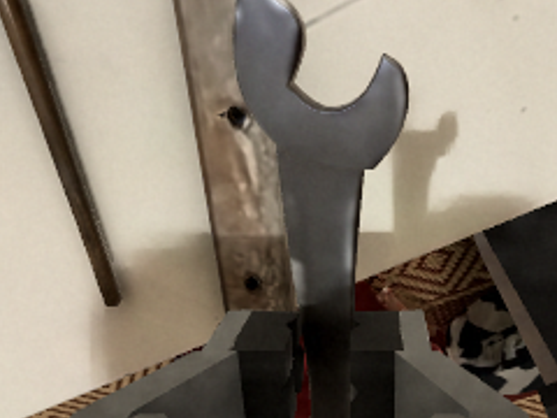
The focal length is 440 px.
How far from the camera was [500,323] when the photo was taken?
54.1 cm

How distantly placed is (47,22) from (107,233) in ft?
0.270

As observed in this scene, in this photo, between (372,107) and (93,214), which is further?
(93,214)

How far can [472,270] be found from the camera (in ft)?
1.840

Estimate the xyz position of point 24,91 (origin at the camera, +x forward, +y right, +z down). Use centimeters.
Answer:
(19.2, -8.9, -4.2)

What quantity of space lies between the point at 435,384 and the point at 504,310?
1.893ft

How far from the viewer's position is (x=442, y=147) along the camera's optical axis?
0.170 m

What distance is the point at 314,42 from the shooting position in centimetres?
16.5

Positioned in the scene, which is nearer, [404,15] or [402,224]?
[404,15]

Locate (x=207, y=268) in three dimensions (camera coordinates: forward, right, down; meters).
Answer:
(0.212, -0.029, 0.028)

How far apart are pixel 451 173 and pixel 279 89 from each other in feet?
0.407

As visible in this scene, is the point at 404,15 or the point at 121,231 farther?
the point at 121,231

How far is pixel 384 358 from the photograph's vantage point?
2.89 inches

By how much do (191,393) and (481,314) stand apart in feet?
1.906

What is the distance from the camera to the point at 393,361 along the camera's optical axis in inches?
2.88

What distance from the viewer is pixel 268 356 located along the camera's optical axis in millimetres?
78

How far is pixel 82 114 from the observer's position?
19.2 cm
